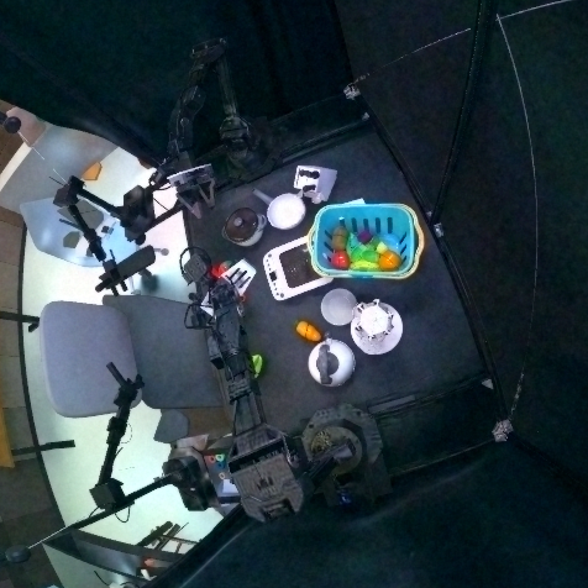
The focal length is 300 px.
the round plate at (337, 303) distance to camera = 82.3 cm
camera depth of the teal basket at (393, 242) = 80.7 cm
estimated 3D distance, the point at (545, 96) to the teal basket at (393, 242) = 62.2 cm
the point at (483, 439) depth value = 62.4 cm
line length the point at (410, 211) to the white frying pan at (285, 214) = 39.0 cm
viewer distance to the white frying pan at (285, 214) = 92.0 cm
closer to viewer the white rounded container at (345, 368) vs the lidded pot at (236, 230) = the white rounded container
